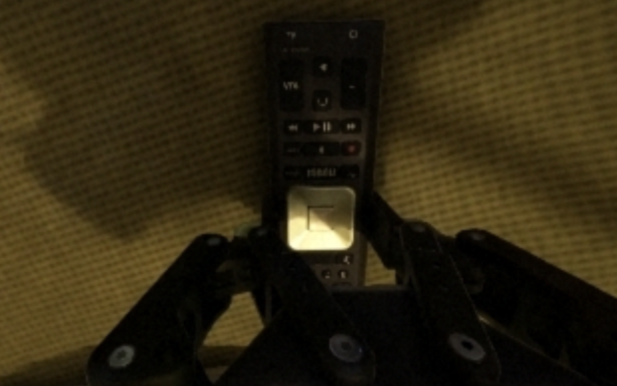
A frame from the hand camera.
depth to point [452, 371] ... 7.4 cm
depth order point [562, 299] vs point [110, 173] - farther ... Point [110, 173]
point [454, 307] observed depth ... 8.7 cm
point [550, 211] z distance from camera ... 19.7 cm
camera range to point [150, 117] ... 14.7 cm
